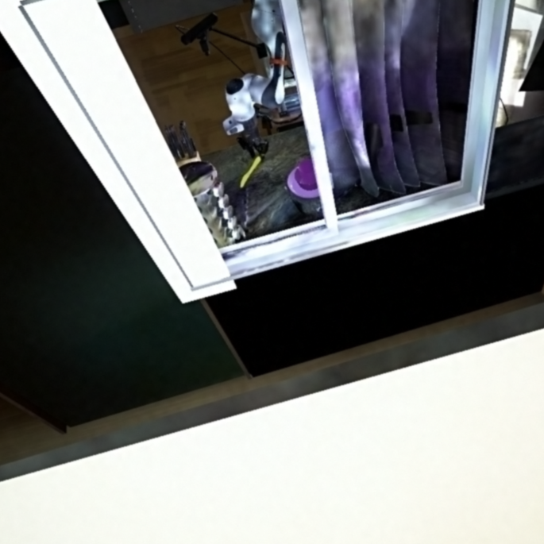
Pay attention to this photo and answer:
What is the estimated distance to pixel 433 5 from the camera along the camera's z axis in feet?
4.60

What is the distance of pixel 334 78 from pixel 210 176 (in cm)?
51.1

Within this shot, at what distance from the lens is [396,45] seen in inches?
59.28

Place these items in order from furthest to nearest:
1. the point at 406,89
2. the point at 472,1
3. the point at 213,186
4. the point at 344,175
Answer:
the point at 344,175, the point at 213,186, the point at 406,89, the point at 472,1

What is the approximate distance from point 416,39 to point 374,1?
0.18 meters

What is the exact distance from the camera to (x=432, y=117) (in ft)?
5.55

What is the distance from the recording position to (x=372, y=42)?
148.0 centimetres

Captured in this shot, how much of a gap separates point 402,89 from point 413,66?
90 millimetres

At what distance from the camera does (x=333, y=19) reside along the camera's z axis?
1390 millimetres

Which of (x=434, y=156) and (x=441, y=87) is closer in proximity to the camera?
(x=441, y=87)

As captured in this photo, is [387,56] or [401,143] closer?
[387,56]

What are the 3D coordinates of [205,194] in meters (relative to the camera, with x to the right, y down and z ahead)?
(-0.214, -0.251, 1.802)

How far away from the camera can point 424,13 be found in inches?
56.14

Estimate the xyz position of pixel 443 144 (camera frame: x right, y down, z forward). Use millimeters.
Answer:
(588, -440, 1831)

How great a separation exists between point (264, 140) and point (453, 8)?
0.92 m

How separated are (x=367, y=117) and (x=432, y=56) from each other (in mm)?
270

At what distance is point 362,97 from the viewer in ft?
5.41

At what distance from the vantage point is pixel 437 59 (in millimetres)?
1572

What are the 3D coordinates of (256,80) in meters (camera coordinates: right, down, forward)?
(-0.053, -0.704, 2.034)

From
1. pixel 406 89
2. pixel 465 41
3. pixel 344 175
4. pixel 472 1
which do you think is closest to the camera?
pixel 472 1

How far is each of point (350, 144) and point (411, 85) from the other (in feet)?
0.85

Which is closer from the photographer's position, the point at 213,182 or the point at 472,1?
the point at 472,1

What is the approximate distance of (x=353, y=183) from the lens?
2.05m
